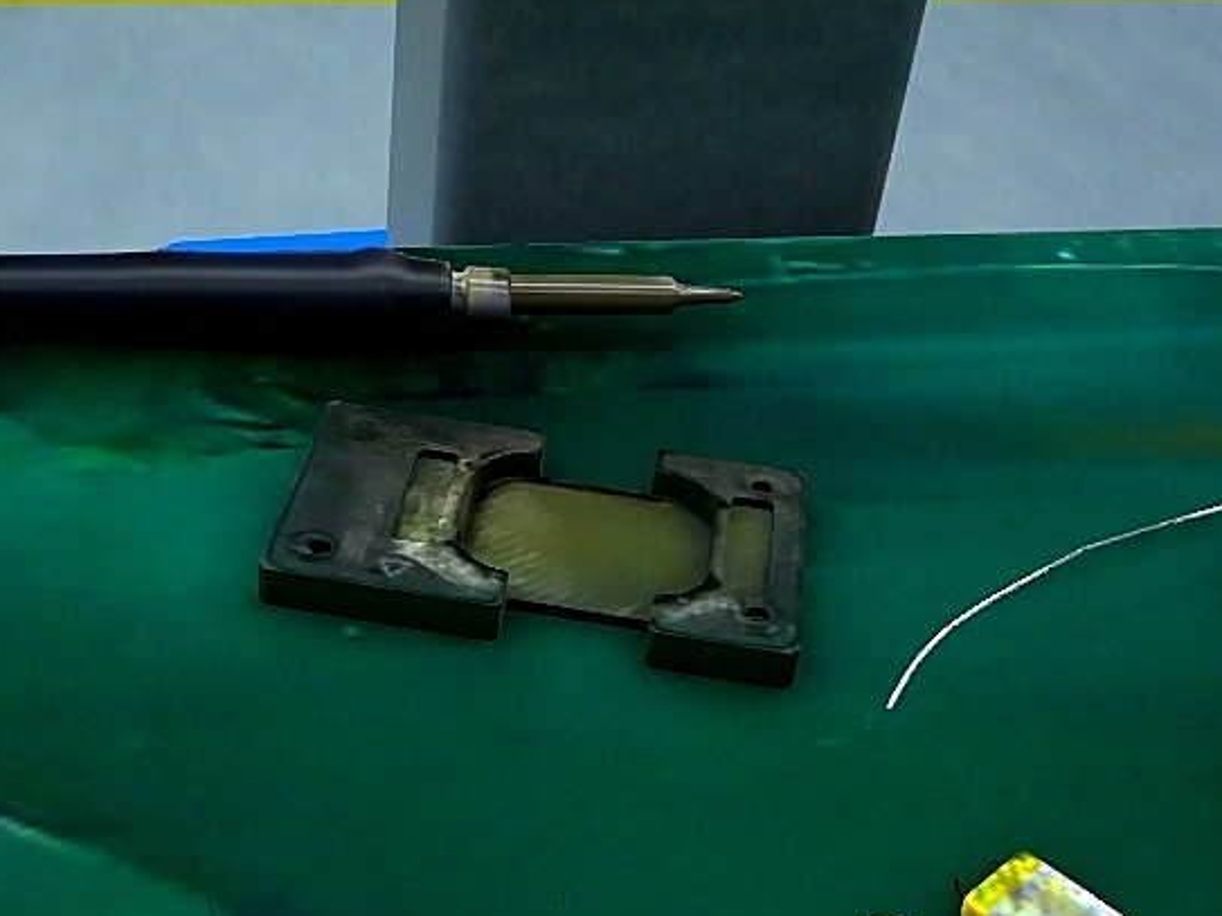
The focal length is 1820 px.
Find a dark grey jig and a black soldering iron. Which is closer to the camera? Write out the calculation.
Dark grey jig: pixel (721, 613), depth ≈ 31.0 cm
Black soldering iron: pixel (151, 291), depth ≈ 37.5 cm
Compare the depths: 31.0 < 37.5
Closer: dark grey jig
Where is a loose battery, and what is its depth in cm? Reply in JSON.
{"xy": [1029, 912], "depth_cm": 26.5}
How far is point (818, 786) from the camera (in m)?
0.290
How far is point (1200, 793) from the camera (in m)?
0.294
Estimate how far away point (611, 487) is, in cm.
34.7
